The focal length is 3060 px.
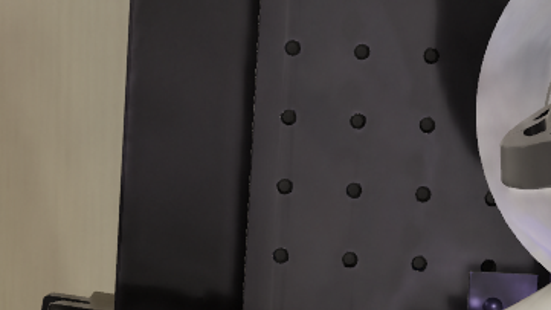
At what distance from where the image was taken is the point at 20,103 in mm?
1940

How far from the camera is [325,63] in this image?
111.9cm

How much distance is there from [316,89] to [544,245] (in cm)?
11.2

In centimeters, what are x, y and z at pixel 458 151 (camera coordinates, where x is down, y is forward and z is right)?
(-0.1, 112.1, 6.7)

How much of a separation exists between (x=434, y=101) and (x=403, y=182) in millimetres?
32

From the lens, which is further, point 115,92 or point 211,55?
point 115,92

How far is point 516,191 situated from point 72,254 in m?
0.918

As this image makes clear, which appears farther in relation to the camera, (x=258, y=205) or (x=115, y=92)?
(x=115, y=92)

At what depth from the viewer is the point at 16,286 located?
194.6 centimetres

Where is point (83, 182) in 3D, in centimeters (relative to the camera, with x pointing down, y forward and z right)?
(1.7, 194.3, -12.2)

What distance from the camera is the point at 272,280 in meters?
1.122

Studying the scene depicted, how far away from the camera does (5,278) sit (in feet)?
6.385

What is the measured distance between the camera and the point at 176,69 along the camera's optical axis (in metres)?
1.132

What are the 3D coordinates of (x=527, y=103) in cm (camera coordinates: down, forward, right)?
(-1.7, 102.0, 8.4)

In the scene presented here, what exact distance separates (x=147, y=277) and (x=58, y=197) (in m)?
0.814

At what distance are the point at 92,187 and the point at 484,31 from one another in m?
0.849

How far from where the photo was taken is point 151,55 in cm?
113.2

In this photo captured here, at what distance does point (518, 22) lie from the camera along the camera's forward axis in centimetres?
105.9

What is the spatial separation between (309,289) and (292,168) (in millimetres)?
45

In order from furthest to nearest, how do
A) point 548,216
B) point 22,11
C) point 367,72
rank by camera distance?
point 22,11
point 367,72
point 548,216

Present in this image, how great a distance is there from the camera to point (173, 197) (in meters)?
1.134

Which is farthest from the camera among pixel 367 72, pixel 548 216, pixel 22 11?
pixel 22 11

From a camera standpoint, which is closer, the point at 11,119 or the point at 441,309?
the point at 441,309
